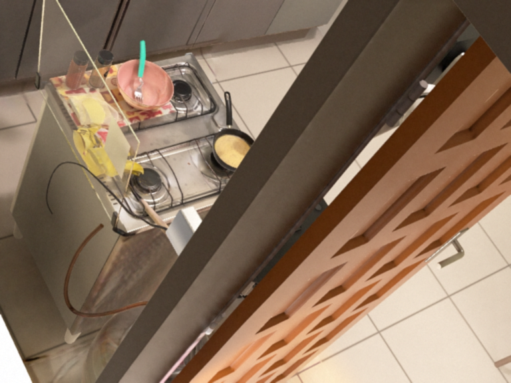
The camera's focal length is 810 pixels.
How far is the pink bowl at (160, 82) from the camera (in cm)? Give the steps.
Real size ≈ 16.4 cm
Edge pixels: (123, 63), (164, 104)
Size in pixels = √((164 - 123)² + (104 - 63)²) = 58 px
Distance = focal length · real size / size in pixels = 810 · 16.4 / 58 = 229.0 cm
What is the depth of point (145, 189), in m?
2.11
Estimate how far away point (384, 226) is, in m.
1.42
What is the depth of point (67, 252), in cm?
237.8
